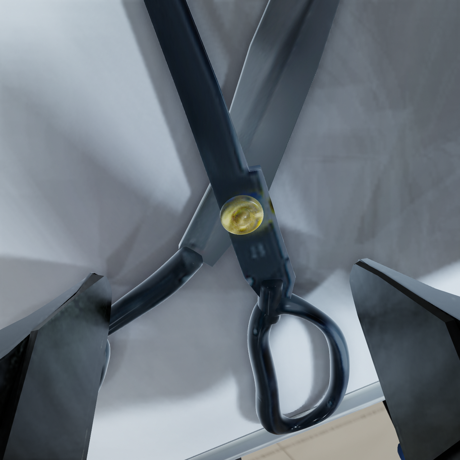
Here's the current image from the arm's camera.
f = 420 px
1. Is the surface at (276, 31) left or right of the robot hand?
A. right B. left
A
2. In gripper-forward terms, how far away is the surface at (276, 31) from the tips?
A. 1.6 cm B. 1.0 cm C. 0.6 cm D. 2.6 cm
D
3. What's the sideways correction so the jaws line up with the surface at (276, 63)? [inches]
Right by 0.6 in.
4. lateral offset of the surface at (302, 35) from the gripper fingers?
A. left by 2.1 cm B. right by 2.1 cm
B
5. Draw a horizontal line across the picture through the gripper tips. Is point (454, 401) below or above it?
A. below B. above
A
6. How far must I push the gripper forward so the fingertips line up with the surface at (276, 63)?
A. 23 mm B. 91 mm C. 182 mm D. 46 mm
A
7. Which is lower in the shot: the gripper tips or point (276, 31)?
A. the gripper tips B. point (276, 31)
A
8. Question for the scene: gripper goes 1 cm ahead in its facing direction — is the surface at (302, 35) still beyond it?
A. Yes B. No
A
